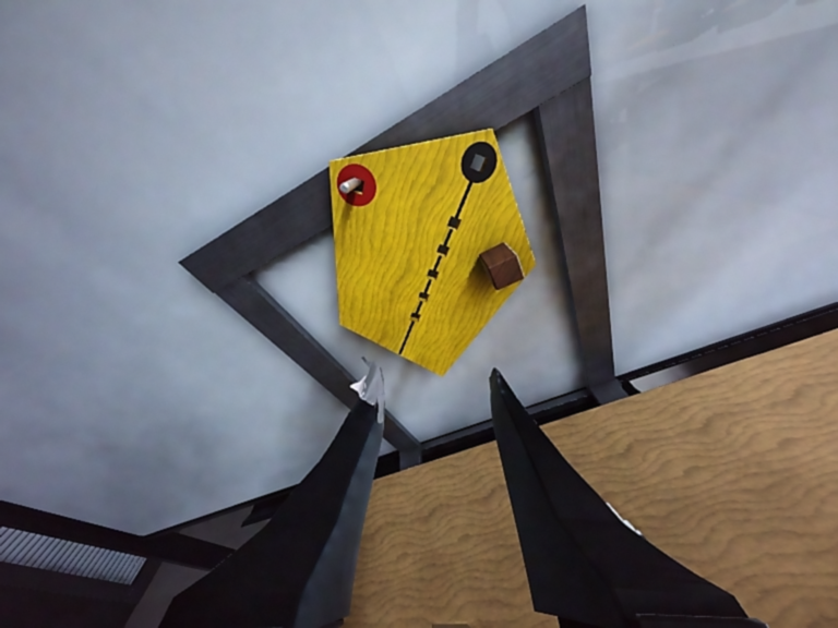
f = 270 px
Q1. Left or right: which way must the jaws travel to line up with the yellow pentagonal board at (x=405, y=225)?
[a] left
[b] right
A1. a

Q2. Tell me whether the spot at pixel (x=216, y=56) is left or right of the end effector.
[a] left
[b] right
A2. a

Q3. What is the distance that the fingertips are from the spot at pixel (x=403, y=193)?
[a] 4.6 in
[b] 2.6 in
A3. a

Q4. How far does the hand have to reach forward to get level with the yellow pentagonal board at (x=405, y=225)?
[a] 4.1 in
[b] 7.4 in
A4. a

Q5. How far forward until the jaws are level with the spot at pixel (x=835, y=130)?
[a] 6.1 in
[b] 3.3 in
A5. a

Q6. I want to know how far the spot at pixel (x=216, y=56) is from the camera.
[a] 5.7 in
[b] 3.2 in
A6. a

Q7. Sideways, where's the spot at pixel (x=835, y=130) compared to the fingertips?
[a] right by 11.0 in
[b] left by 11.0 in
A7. a

